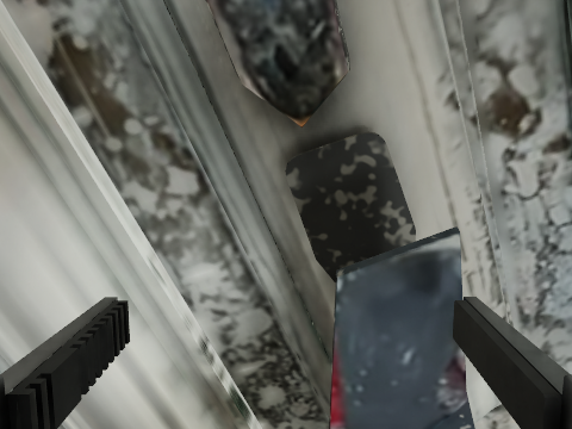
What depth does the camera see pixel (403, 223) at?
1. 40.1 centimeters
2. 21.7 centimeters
2.

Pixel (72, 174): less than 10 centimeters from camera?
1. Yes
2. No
2.

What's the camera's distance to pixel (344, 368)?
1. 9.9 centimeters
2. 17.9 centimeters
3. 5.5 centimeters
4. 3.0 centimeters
2.

